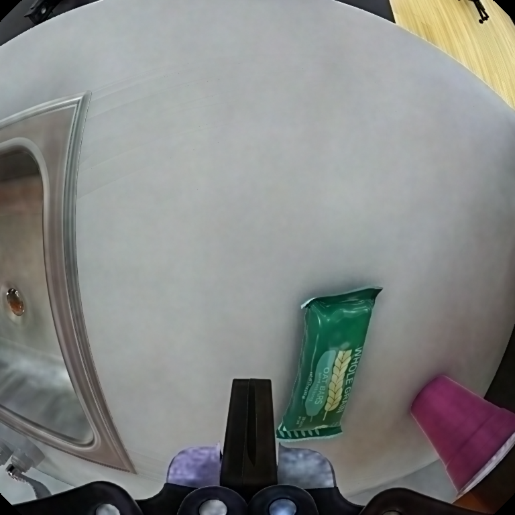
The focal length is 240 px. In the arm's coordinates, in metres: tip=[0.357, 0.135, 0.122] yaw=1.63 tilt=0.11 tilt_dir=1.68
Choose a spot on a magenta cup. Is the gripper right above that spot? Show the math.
Magenta cup: pixel (473, 418)
Going straight down, the gripper lands at: (241, 311)
Offset right in the image ≈ 0.187 m
Offset up in the image ≈ -0.095 m
Image right, in the arm's axes = (cos(yaw), sin(yaw)) = (cos(1.63), sin(1.63)) = (-0.059, 0.998)
Image up, in the arm's axes = (-sin(yaw), cos(yaw)) = (-0.998, -0.059)
Move = offset right × image right + offset up × image up = 0.187 × (-0.059, 0.998) + (-0.095) × (-0.998, -0.059) = (0.084, 0.192) m
New position = tip + move = (0.357, 0.135) + (0.084, 0.192) = (0.441, 0.327) m
Length of the move = √(0.084² + 0.192²) = 0.210 m
Lined up (within 0.02 m)? 0.210 ≥ 0.02, so no
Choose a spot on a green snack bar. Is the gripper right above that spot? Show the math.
Green snack bar: pixel (330, 347)
Going straight down, the gripper lands at: (241, 311)
Offset right in the image ≈ 0.051 m
Offset up in the image ≈ -0.016 m
Image right, in the arm's axes = (cos(yaw), sin(yaw)) = (cos(1.63), sin(1.63)) = (-0.059, 0.998)
Image up, in the arm's axes = (-sin(yaw), cos(yaw)) = (-0.998, -0.059)
Move = offset right × image right + offset up × image up = 0.051 × (-0.059, 0.998) + (-0.016) × (-0.998, -0.059) = (0.013, 0.052) m
New position = tip + move = (0.357, 0.135) + (0.013, 0.052) = (0.370, 0.187) m
Length of the move = √(0.013² + 0.052²) = 0.054 m
Lined up (within 0.02 m)? 0.054 ≥ 0.02, so no
